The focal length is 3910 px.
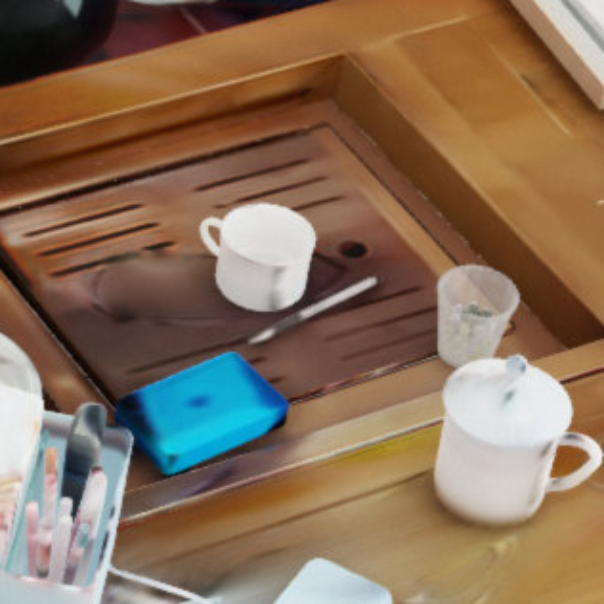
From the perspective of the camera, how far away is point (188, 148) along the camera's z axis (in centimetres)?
330.5

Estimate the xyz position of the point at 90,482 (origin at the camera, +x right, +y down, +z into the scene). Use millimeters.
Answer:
(-147, 126, 2721)

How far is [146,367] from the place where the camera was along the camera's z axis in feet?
10.106

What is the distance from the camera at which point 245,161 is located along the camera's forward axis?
3.297m

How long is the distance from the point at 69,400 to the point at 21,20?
1312 millimetres

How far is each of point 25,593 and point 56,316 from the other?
487 mm

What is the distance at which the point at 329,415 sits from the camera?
120.90 inches

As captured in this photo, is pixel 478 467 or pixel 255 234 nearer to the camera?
pixel 478 467

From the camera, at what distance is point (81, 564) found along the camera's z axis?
2723 mm

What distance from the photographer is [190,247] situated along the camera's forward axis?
3.201m

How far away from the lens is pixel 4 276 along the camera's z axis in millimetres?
3145

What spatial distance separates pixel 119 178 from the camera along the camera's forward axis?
3261mm

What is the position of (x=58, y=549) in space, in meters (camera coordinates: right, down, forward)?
(-0.168, 0.171, 2.687)

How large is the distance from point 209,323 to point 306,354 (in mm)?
83

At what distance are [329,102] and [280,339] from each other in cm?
32.6
